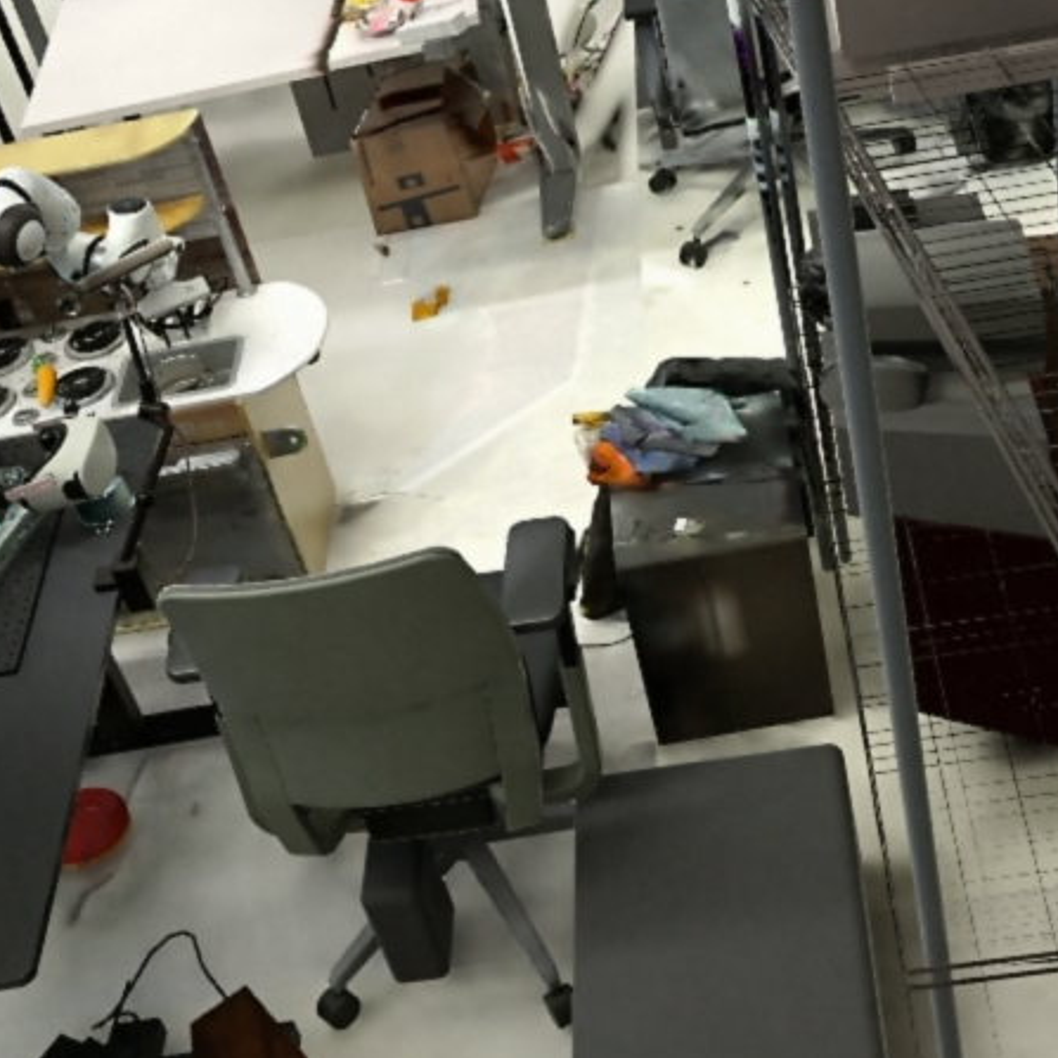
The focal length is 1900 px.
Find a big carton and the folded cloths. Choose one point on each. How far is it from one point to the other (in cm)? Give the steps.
Big carton: at (415, 152), depth ≈ 500.6 cm
Folded cloths: at (687, 420), depth ≈ 339.2 cm
Offset across the image ≈ 100.1 cm
Depth offset = 500.6 - 339.2 = 161.4 cm
Straight-line distance = √(offset across the image² + depth offset²) = √(100.1² + 161.4²) = 189.9 cm
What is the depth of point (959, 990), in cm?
300.6
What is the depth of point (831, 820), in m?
2.913
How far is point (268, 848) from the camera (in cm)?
349.2
